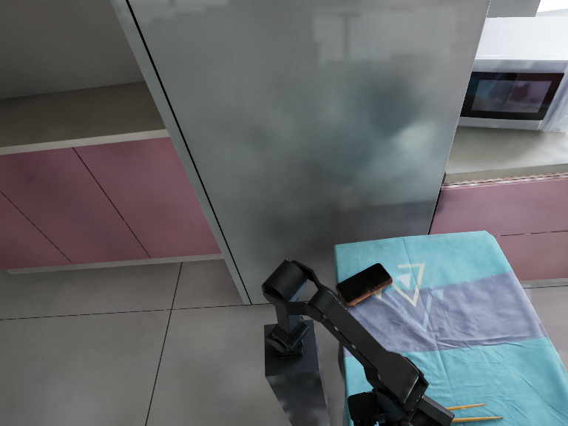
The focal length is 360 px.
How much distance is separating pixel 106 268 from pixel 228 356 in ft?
3.19

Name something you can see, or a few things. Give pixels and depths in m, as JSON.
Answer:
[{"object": "black phone", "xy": [356, 288], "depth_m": 1.046}]

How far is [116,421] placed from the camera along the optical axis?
159.9 cm

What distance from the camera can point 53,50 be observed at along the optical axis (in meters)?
1.59

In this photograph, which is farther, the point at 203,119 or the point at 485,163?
the point at 485,163

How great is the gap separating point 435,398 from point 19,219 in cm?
197.1

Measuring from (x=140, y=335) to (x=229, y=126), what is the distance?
132.4 cm

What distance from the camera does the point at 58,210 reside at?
176.7cm

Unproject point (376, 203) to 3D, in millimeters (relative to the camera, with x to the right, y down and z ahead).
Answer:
(323, -35, 1281)

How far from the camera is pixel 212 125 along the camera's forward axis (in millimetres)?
1039

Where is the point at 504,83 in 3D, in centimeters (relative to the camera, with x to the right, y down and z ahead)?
(70.4, -41.4, 116.2)

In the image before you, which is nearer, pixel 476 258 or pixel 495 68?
pixel 476 258

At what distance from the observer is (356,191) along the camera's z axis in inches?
48.81

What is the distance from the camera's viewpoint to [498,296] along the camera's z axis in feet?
3.25

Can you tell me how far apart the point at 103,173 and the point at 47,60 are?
572 millimetres

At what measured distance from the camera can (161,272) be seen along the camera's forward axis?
6.892 ft

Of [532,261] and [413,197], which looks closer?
[413,197]

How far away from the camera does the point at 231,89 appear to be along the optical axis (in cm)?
95.5
